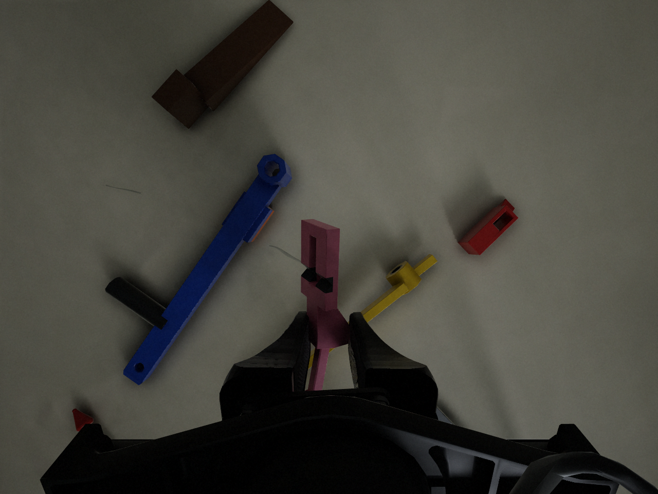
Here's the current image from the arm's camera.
What's the depth to the blue bar at <228, 243>? Answer: 22.8 cm
Give the depth of the point at <329, 140> relative to the camera. Answer: 24.6 cm
Which is closer to the camera if you compare the point at <398, 476> and the point at <128, 32>? Answer: the point at <398, 476>
